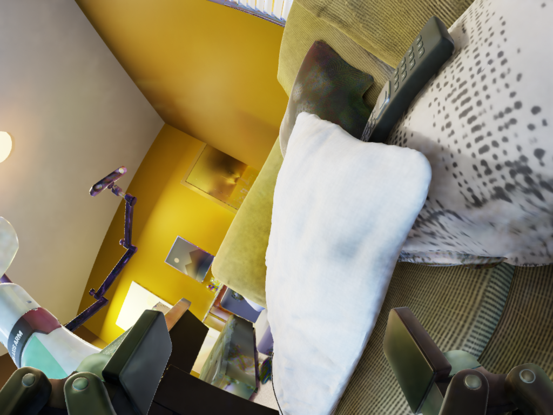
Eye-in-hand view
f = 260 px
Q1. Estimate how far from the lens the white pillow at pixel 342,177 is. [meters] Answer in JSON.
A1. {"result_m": 0.15}

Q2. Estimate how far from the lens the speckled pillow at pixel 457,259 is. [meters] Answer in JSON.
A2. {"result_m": 0.23}

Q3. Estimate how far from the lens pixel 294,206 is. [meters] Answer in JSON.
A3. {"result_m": 0.20}

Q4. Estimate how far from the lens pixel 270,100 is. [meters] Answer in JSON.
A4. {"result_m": 1.82}

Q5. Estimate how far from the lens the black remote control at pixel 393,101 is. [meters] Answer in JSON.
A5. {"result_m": 0.20}

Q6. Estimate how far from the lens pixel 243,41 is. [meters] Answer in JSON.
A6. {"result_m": 1.27}

